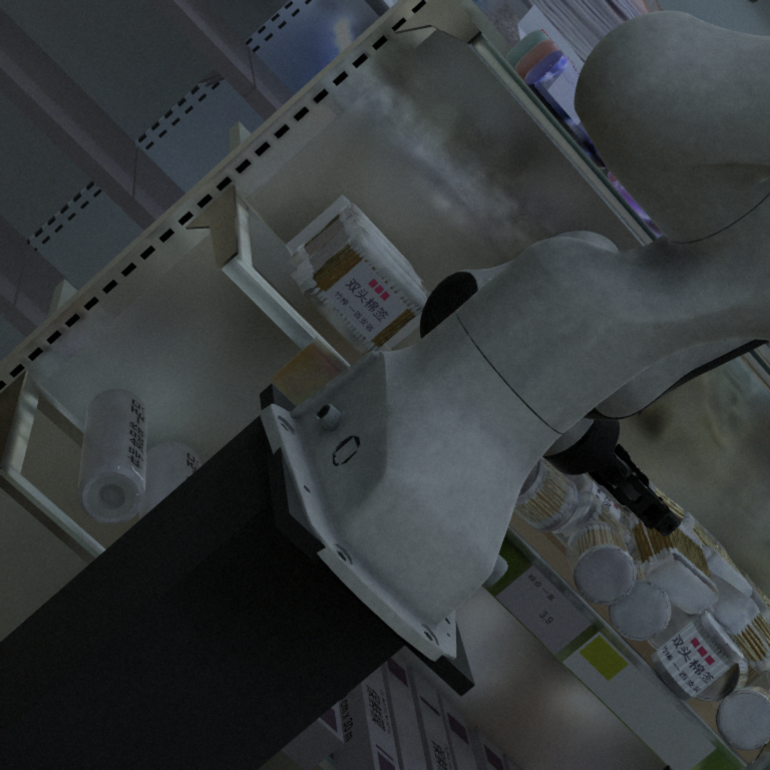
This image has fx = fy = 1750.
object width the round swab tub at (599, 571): 0.06 m
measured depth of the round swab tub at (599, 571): 1.66 m
